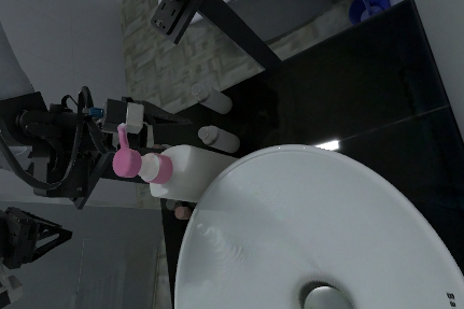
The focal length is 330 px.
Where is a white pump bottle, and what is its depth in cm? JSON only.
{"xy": [196, 169], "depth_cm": 40.7}
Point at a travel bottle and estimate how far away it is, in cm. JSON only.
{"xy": [227, 144], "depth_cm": 54.3}
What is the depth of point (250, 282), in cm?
49.0
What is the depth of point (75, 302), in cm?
128.1
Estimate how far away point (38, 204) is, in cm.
115.2
